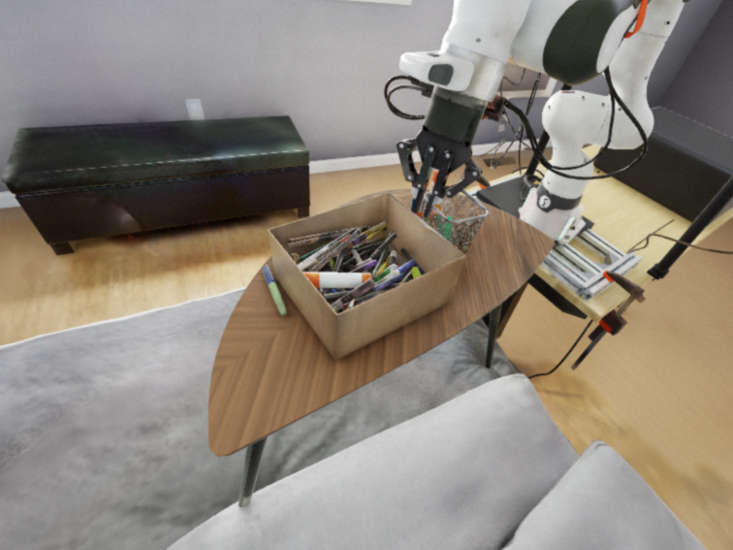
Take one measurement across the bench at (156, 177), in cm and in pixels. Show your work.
Real size ≈ 53.0 cm
Opposite edges: (153, 122), (159, 228)
Apparent size = √((159 − 153)² + (228 − 122)²) = 106 px
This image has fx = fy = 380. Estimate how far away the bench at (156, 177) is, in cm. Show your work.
Distance = focal length × real size ÷ apparent size = 380 × 53.0 ÷ 106 = 190.0 cm
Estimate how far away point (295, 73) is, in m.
2.111
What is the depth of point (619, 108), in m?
0.865
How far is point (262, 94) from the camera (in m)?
2.114
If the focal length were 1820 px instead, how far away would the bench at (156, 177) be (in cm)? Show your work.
Distance = focal length × real size ÷ apparent size = 1820 × 53.0 ÷ 106 = 910.0 cm
